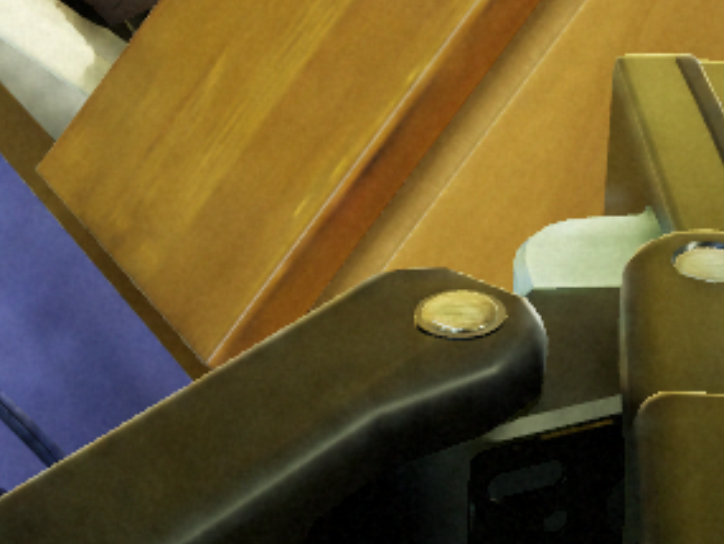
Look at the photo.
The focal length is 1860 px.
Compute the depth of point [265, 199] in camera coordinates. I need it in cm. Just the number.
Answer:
45.9
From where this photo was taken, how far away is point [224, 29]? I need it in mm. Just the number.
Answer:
505
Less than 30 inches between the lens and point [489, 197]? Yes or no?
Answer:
yes
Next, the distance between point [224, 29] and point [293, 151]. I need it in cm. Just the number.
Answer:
6.1
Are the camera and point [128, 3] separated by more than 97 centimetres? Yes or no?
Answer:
no
